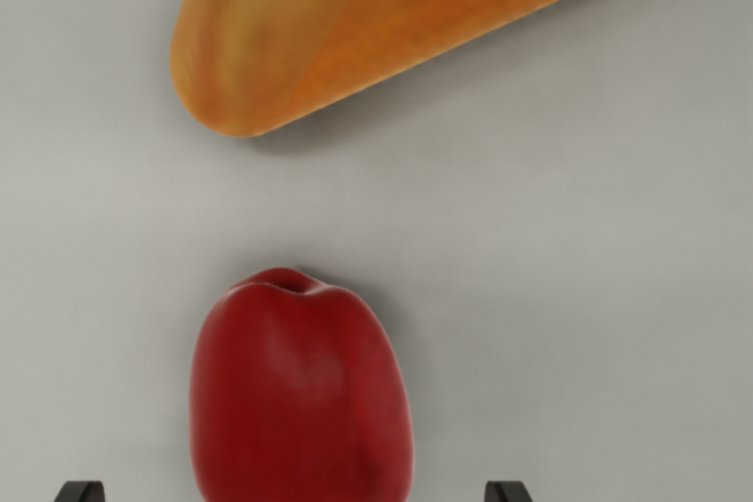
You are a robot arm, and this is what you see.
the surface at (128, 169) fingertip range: 10.3 cm.
